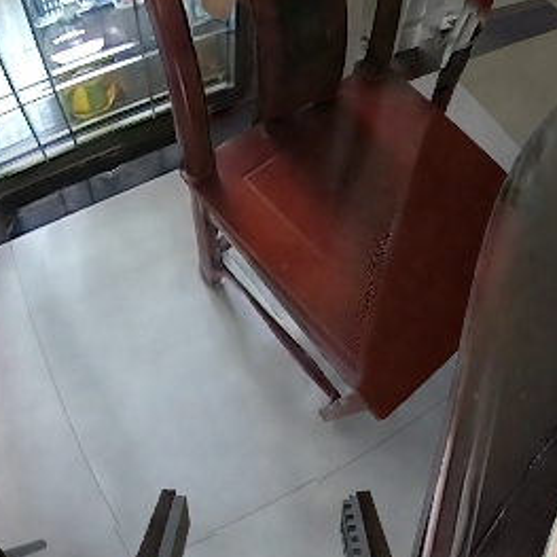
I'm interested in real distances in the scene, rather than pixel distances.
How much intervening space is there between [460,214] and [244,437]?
1.948 feet

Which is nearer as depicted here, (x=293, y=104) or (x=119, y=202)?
(x=293, y=104)

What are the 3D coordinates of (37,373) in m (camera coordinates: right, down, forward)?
(-0.518, 0.227, 0.930)

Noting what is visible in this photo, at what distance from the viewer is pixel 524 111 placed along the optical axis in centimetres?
132.7

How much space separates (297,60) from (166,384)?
2.239 ft

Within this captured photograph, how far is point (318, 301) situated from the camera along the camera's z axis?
608mm

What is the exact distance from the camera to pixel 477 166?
710 mm

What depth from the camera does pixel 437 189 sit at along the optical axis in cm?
68.7

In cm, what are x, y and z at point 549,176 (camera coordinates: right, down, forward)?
(19.8, -6.6, 29.9)

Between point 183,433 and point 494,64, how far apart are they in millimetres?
1488

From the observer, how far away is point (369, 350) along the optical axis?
0.588 m

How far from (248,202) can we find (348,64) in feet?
0.885

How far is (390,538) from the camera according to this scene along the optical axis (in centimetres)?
86.2

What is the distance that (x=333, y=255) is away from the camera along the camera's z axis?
0.634 m

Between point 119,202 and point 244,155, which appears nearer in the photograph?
point 244,155

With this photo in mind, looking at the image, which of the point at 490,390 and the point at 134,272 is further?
the point at 134,272

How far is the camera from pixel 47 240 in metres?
1.046
